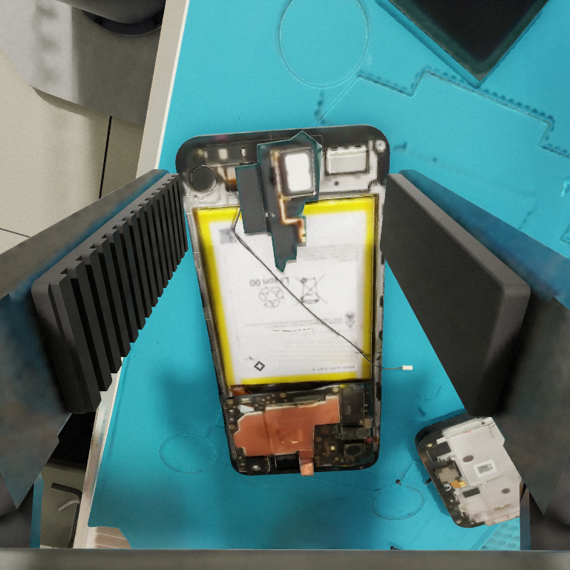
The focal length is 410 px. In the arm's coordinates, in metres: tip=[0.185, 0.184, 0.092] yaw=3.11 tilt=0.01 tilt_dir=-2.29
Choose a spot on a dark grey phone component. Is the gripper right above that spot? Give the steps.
Dark grey phone component: at (277, 181)
Going straight down, the gripper lands at: (283, 183)
Error right in the picture ≈ -0.002 m
Error up in the picture ≈ 0.000 m
Picture right, in the arm's axes = (cos(yaw), sin(yaw)) = (cos(3.11), sin(3.11)) = (-1.000, 0.032)
Picture up, in the arm's axes = (-sin(yaw), cos(yaw)) = (-0.032, -1.000)
Move = error right × picture right + error up × picture up = -0.002 × (-1.000, 0.032) + 0.000 × (-0.032, -1.000) = (0.002, 0.000) m
New position = tip + move = (0.185, 0.184) + (0.002, 0.000) = (0.187, 0.184) m
Length of the move = √(0.002² + 0.000²) = 0.002 m
Lined up (within 0.02 m)? 0.002 < 0.02, so yes
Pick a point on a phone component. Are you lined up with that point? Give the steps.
Phone component: at (447, 470)
Going straight down, the gripper lands at: (283, 183)
Error right in the picture ≈ 0.075 m
Error up in the picture ≈ -0.130 m
Picture right, in the arm's axes = (cos(yaw), sin(yaw)) = (cos(3.11), sin(3.11)) = (-1.000, 0.032)
Picture up, in the arm's axes = (-sin(yaw), cos(yaw)) = (-0.032, -1.000)
Move = error right × picture right + error up × picture up = 0.075 × (-1.000, 0.032) + (-0.130) × (-0.032, -1.000) = (-0.071, 0.132) m
New position = tip + move = (0.185, 0.184) + (-0.071, 0.132) = (0.114, 0.316) m
Length of the move = √((-0.071)² + 0.132²) = 0.150 m
Lined up (within 0.02 m)? 0.150 ≥ 0.02, so no
